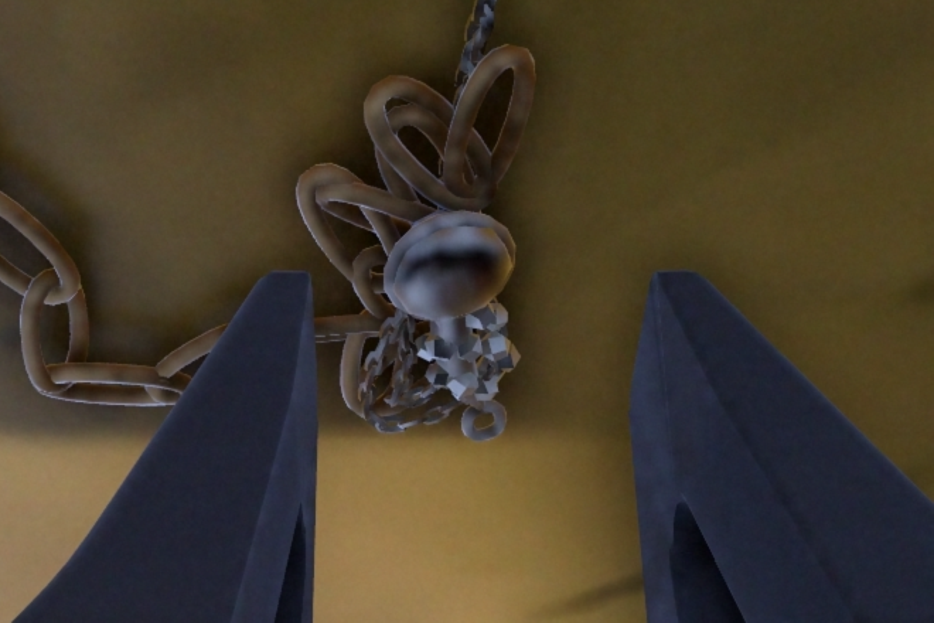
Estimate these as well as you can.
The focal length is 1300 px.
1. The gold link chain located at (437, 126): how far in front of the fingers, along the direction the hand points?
Approx. 0.9 cm.
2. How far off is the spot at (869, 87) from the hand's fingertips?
Approx. 3.2 cm.
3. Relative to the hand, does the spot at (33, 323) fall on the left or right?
Left.
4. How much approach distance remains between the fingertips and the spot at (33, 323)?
Approx. 0.6 cm.
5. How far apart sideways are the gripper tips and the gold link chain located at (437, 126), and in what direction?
Left by 0.3 cm.
